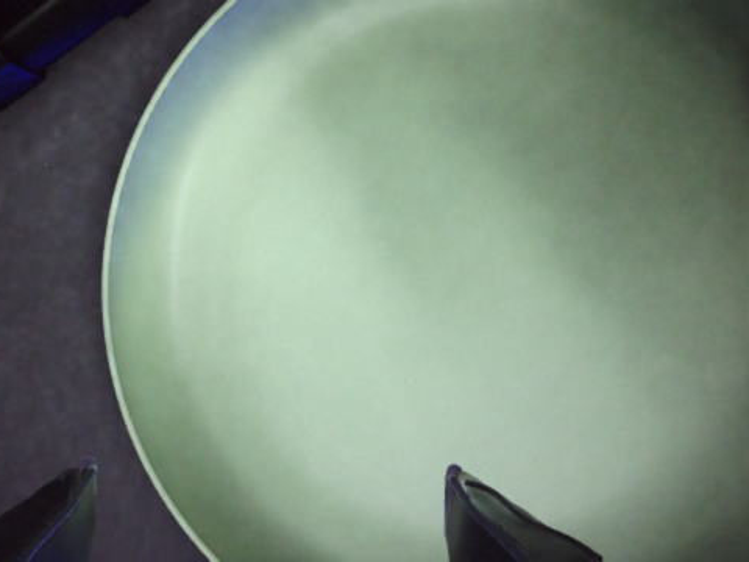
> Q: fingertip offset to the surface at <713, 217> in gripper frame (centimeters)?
10.7 cm right / 2.6 cm up / 7.9 cm forward
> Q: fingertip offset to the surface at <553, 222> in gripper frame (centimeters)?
7.4 cm right / 2.2 cm up / 9.3 cm forward
